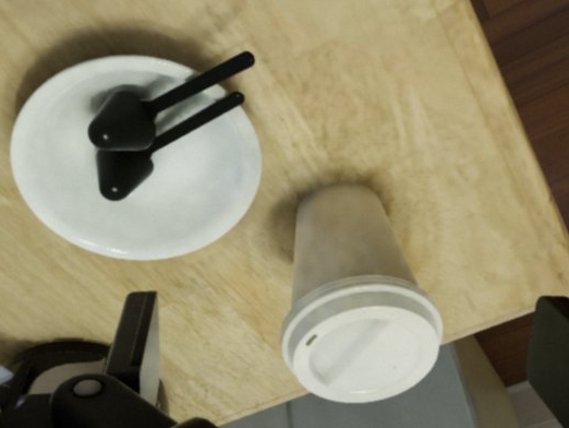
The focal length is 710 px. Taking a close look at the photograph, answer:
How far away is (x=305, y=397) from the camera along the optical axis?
158.0 cm

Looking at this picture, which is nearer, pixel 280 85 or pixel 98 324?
pixel 280 85

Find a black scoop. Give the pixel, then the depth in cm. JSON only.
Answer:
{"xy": [128, 121], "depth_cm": 37.4}

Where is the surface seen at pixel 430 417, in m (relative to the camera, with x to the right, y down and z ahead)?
(0.287, 0.402, 1.401)

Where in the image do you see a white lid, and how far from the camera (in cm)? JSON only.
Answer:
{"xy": [361, 340], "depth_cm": 38.3}

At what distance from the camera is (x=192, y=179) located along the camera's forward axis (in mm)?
434

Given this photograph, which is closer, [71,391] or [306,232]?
[71,391]

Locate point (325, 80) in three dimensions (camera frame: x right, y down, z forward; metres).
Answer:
(0.023, -0.076, 0.406)

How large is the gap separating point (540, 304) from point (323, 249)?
248 mm

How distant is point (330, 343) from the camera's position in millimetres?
385

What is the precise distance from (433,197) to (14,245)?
0.285m

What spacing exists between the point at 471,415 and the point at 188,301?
40.24 inches

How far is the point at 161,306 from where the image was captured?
527 millimetres

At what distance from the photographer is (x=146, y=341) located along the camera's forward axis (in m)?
0.129

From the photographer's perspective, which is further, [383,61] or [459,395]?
[459,395]

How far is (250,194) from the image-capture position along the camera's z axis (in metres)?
0.411

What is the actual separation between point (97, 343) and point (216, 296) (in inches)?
4.26

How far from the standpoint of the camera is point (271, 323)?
21.56 inches

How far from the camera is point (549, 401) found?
155 millimetres
